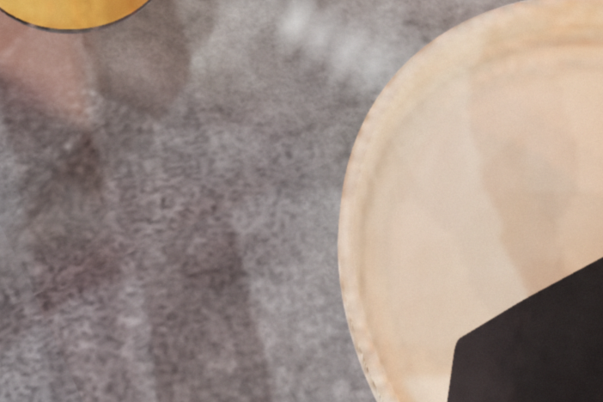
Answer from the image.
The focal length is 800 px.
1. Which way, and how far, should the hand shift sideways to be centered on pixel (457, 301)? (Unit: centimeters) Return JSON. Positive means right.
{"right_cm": 6.9}
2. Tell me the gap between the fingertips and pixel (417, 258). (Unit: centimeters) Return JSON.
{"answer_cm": 16.2}
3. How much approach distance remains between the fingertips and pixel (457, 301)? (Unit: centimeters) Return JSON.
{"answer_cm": 13.1}
